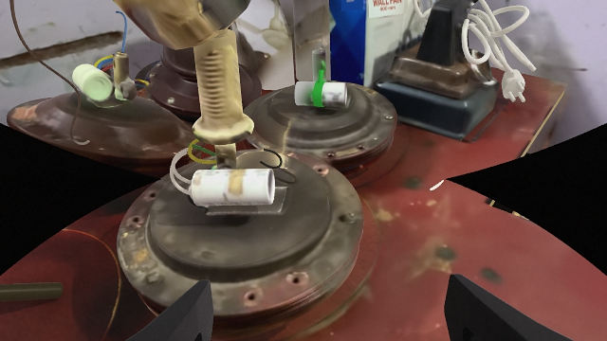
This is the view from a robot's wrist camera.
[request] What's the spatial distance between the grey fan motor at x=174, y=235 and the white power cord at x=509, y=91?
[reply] 22.1 inches.
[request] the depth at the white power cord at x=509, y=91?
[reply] 26.9 inches.
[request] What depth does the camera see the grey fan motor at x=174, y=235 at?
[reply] 14.1 inches.
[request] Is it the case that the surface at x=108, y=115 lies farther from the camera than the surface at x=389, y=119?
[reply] No.
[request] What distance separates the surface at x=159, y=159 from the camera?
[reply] 18.9 inches.
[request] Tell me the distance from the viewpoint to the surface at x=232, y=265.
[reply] 13.0 inches.
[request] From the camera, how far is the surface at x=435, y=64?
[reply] 26.0 inches.
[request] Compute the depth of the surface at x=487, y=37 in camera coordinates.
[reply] 25.1 inches.
